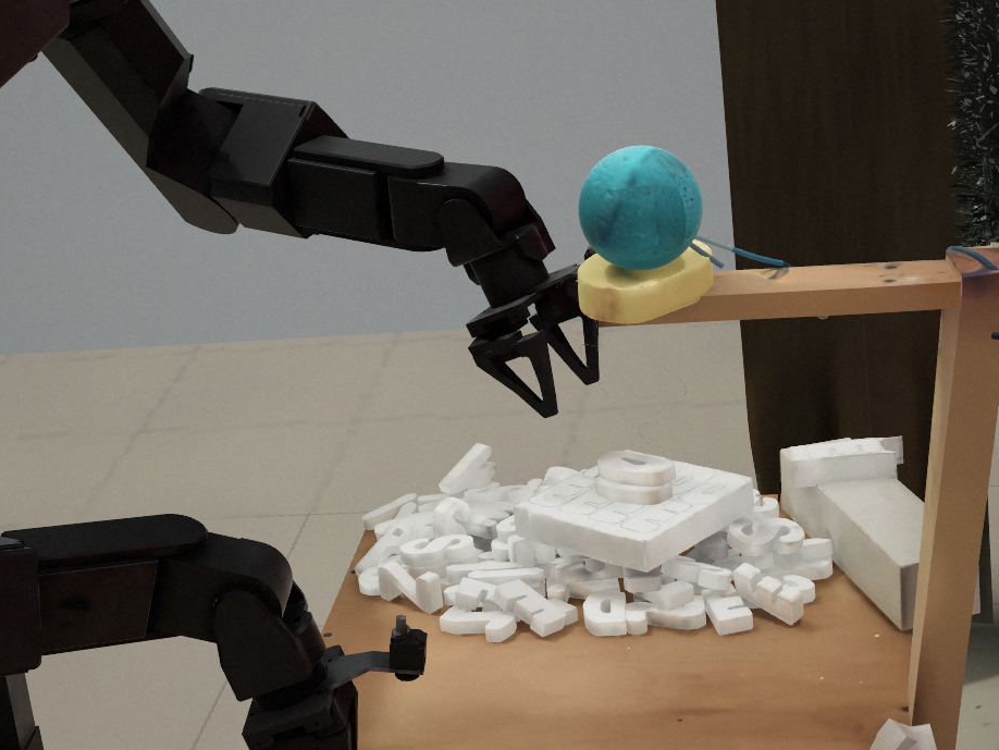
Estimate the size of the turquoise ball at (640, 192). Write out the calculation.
Physical span: about 8.4 cm
Opposite edges: (640, 145), (640, 269)
Span in the image = 269 - 145 = 124 px
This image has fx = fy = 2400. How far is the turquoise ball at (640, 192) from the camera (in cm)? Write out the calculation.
Distance = focal length * physical span / span in the image = 2400 * 8.4 / 124 = 162.6 cm
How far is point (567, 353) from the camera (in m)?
2.089
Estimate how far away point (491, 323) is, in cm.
204.1
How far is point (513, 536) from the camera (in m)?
2.064
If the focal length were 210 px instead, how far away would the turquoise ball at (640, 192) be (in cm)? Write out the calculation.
Distance = focal length * physical span / span in the image = 210 * 8.4 / 124 = 14.2 cm
